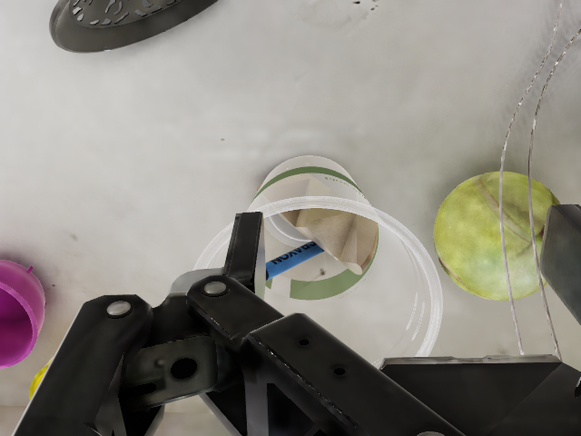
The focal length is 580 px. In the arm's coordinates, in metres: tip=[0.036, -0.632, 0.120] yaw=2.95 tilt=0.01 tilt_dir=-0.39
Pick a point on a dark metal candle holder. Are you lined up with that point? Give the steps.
Dark metal candle holder: pixel (65, 39)
Spot straight below the gripper: (355, 109)
Offset right in the picture ≈ -0.118 m
Offset up in the picture ≈ 0.045 m
Picture right, in the arm's axes = (cos(yaw), sin(yaw)) = (cos(2.95), sin(2.95)) = (-0.982, 0.190)
Picture up, in the arm's axes = (-sin(yaw), cos(yaw)) = (-0.190, -0.982)
Move = offset right × picture right + offset up × picture up = -0.118 × (-0.982, 0.190) + 0.045 × (-0.190, -0.982) = (0.107, -0.067) m
Target = tip + move = (0.036, -0.632) + (0.107, -0.067) = (0.143, -0.699) m
Length of the move = √(0.107² + (-0.067)²) = 0.126 m
Lined up (within 0.02 m)? 0.126 ≥ 0.02, so no
